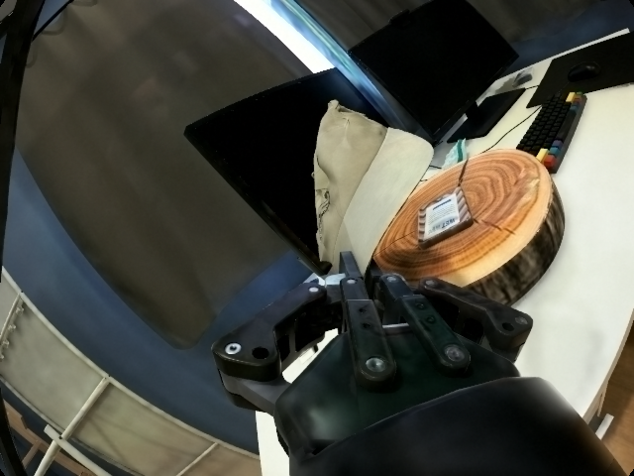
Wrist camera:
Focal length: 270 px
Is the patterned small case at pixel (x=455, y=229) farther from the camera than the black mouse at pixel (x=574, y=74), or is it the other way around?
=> The black mouse lies farther out.
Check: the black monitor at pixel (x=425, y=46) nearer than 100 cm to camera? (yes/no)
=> yes
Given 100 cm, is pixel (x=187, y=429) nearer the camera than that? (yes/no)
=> yes
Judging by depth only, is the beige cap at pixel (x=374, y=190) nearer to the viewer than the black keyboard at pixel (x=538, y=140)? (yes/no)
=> yes
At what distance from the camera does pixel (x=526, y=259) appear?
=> Looks like 21.7 cm.
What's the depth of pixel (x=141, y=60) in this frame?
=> It's 57.6 cm away.
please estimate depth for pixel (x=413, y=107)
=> About 61.9 cm from the camera.
